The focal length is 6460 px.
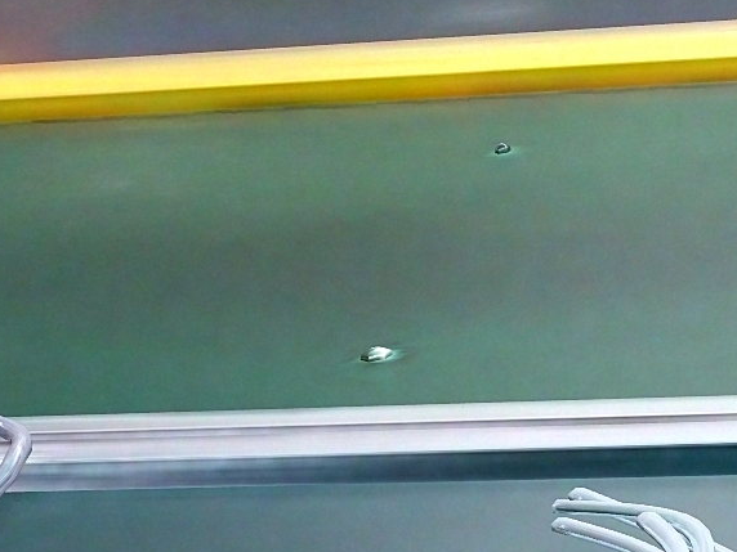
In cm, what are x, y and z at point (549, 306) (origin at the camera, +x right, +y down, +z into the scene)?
(4.9, 0.8, 176.4)

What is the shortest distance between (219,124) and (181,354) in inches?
11.28

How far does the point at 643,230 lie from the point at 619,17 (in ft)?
0.964

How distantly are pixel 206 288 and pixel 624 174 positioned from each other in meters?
0.134

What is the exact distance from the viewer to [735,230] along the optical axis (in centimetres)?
180.8

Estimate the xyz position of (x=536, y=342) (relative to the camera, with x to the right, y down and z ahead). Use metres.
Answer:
(0.045, 0.018, 1.729)

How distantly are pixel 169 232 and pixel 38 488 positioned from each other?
314 mm

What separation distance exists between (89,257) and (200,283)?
0.216 ft

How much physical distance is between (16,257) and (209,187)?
0.076m

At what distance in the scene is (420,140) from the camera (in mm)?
1989

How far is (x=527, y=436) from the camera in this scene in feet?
5.124

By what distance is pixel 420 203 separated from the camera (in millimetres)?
1908

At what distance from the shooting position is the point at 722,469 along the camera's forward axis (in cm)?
152.8

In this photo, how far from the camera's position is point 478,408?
62.79 inches

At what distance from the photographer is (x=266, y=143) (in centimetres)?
202.4

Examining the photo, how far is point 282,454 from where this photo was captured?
5.207ft

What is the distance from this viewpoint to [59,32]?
2.254 meters

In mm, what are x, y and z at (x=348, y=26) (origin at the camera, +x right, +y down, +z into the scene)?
(-7, -84, 2176)
